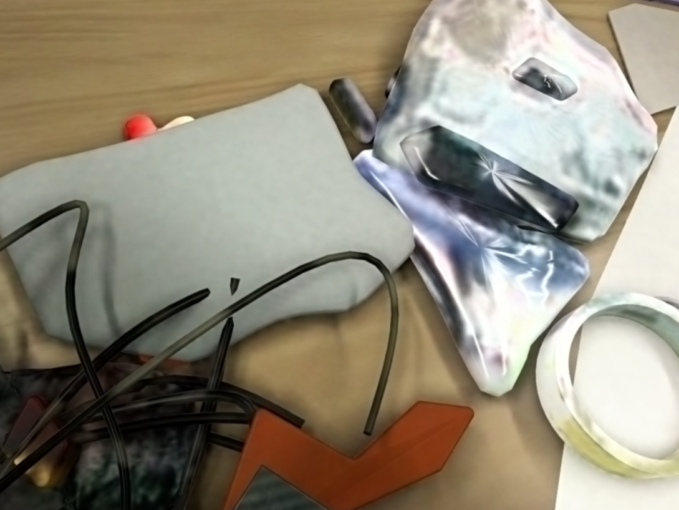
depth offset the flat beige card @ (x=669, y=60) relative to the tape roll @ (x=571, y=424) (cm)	13.8
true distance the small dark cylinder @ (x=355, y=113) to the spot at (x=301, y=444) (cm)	19.4
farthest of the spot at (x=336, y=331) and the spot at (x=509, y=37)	spot at (x=509, y=37)
